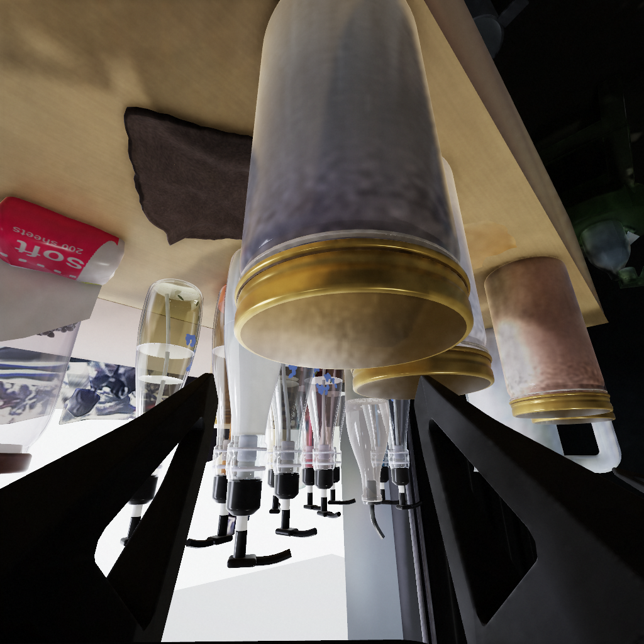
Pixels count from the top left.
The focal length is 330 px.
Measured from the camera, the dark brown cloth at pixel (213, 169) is 262 millimetres away.
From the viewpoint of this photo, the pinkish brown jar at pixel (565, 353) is 330 millimetres away.
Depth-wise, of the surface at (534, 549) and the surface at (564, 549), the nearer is the surface at (564, 549).
